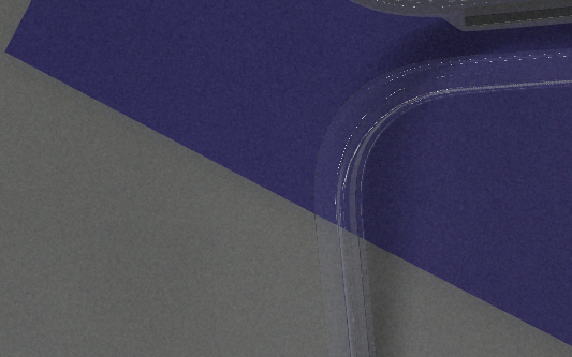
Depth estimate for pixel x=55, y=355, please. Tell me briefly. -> Depth: 26.3 inches.
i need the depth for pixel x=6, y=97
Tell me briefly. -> Depth: 26.5 inches.
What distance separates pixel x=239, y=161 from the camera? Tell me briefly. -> 26.1 inches, roughly.
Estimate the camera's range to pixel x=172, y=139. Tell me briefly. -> Depth: 26.3 inches.
